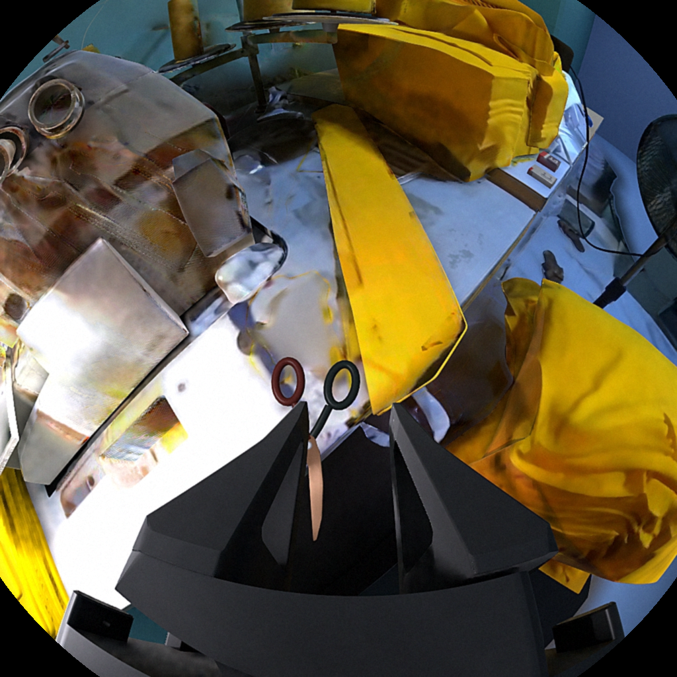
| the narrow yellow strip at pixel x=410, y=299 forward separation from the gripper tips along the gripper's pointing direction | 9.2 cm. |
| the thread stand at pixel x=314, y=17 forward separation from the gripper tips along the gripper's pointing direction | 13.3 cm. |
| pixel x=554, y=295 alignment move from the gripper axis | 29.2 cm right / 2.4 cm down. |
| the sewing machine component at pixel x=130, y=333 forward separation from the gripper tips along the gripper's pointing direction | 3.8 cm. |
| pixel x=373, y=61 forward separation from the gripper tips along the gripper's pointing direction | 26.0 cm. |
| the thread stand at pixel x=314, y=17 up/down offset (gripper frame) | 23.1 cm up. |
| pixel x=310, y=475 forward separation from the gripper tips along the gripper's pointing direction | 0.7 cm. |
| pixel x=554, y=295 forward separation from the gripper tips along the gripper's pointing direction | 24.0 cm. |
